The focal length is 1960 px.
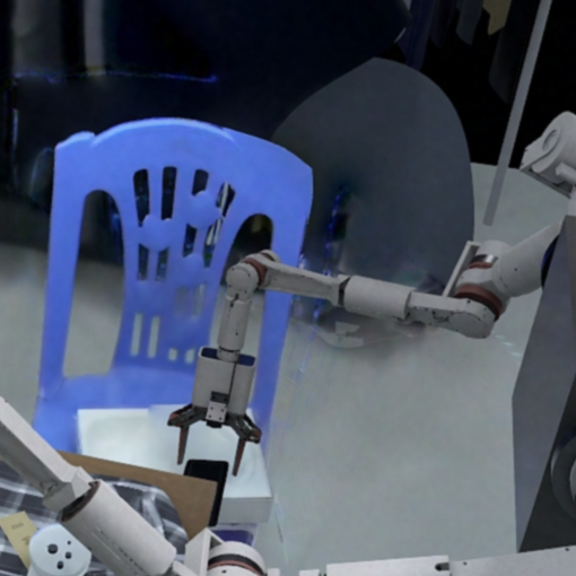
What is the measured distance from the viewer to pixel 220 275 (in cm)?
317.6

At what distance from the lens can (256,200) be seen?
3082 mm

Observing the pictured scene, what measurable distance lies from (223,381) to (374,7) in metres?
0.949

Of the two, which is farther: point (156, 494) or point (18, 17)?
point (18, 17)

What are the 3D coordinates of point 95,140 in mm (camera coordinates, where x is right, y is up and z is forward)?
(-300, 230, 3065)

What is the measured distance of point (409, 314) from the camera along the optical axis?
109.60 inches

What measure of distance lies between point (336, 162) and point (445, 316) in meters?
1.229

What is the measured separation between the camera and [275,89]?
3651 millimetres

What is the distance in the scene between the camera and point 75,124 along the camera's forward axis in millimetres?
3650

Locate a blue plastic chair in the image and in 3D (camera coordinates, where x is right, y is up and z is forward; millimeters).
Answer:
(86, 160), at (-313, 197, 3054)

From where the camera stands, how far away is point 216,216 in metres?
3.110

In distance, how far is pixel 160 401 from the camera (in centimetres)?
322.0

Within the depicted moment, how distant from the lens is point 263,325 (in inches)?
125.09

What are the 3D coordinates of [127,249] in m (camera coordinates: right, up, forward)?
(-0.258, 0.063, 3.151)

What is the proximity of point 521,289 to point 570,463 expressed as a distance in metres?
0.698

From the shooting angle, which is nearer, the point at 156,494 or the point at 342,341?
the point at 156,494

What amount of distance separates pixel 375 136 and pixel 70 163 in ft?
3.491

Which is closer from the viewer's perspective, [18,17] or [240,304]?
[240,304]
